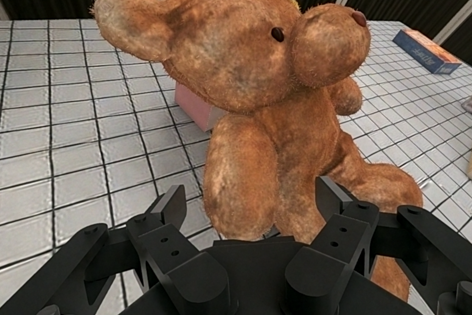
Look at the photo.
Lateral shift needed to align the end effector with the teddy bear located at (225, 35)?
1.8 cm left.

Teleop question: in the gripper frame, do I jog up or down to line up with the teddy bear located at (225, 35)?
Up.

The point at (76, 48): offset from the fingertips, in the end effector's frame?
28.9 cm left / 14.3 cm up / 25.6 cm forward.

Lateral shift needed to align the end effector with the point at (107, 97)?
20.6 cm left.

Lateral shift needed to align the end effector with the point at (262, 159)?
1.1 cm right.

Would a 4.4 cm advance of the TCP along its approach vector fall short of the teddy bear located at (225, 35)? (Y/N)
N.

